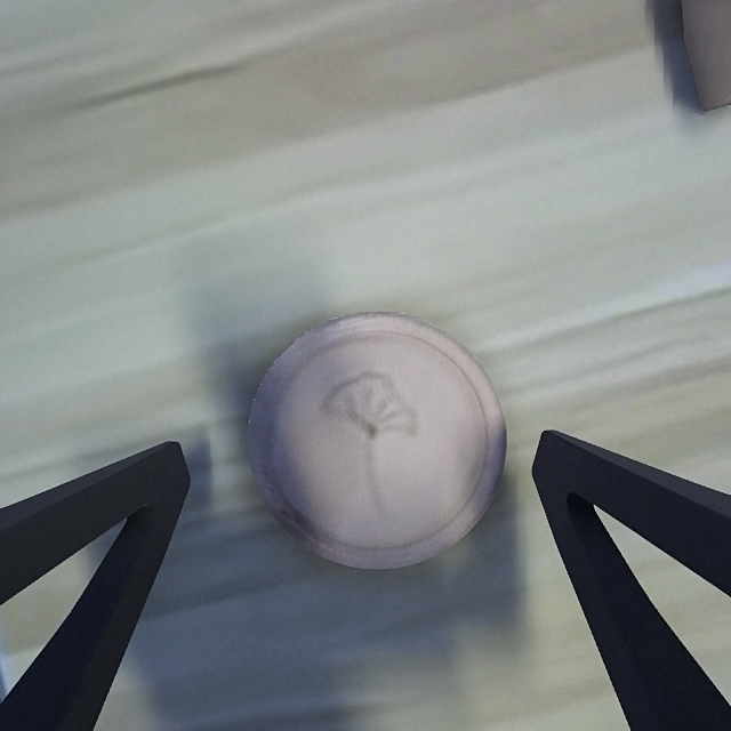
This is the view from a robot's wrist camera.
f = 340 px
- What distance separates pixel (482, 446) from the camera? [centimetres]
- 10.3 centimeters
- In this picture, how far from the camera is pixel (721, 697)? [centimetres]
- 5.3 centimeters
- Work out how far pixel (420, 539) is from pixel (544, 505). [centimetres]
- 3.9 centimeters
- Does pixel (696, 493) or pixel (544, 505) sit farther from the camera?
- Pixel (544, 505)
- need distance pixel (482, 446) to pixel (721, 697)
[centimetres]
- 6.0 centimeters
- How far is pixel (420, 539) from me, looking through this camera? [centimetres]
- 10.3 centimeters
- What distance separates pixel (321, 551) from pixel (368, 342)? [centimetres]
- 6.5 centimeters
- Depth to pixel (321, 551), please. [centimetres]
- 10.2 centimeters
